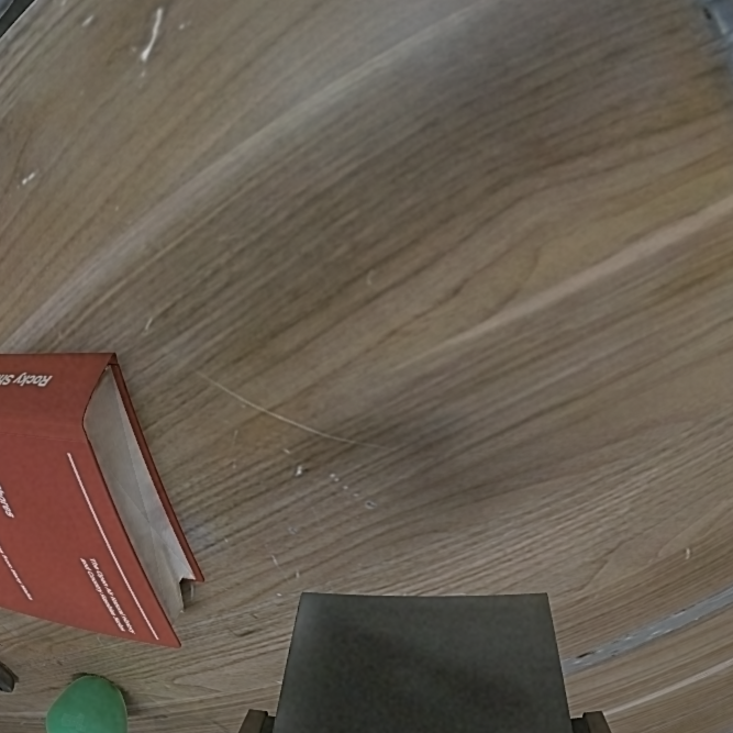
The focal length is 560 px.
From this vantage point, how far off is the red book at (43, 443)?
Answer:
22.0 centimeters.
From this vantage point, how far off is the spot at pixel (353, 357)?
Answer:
22.8 centimeters.
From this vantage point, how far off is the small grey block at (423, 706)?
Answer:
9.2 centimeters.
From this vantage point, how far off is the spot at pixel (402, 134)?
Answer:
18.5 centimeters.
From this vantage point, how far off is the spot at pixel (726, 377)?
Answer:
21.5 centimeters.
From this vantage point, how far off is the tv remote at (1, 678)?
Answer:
41.5 centimeters.
